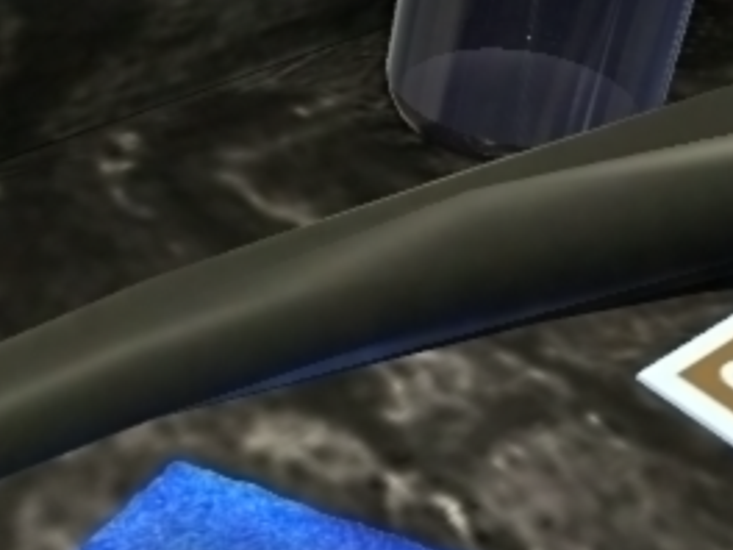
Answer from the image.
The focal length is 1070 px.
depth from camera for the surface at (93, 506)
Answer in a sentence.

In camera coordinates, the surface at (93, 506) has a depth of 17 cm.

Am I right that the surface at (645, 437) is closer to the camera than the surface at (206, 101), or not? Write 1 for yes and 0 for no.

1

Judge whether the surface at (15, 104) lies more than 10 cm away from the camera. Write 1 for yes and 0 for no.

1

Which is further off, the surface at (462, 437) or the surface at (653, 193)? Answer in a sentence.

Comparing how far the surface at (462, 437) and the surface at (653, 193) are from the camera, the farther is the surface at (462, 437).

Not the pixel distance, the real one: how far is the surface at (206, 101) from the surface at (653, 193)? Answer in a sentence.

The 3D distance between the surface at (206, 101) and the surface at (653, 193) comes to 26 cm.

